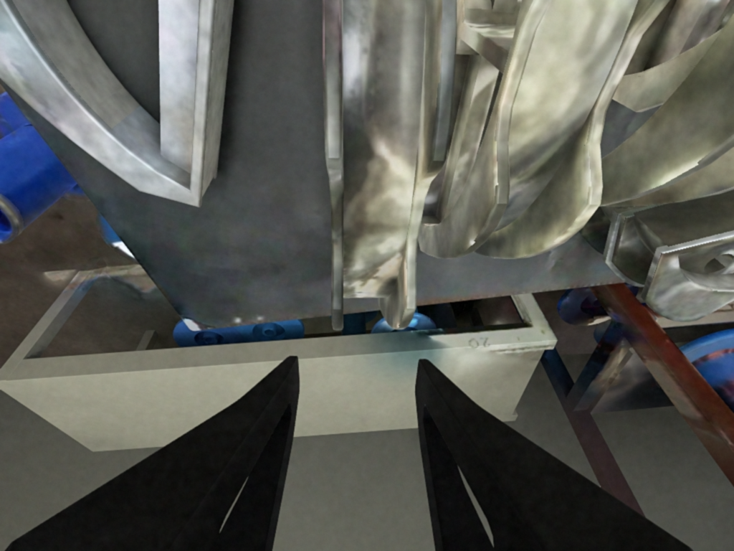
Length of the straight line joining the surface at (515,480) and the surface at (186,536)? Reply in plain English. Somewhere around 4.7 cm.
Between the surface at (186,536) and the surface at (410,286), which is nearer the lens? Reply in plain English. Looks like the surface at (186,536).
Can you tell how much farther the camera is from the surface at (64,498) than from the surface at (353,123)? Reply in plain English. The surface at (64,498) is 131.9 cm farther back.
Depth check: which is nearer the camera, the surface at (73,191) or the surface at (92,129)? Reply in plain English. Looks like the surface at (92,129).
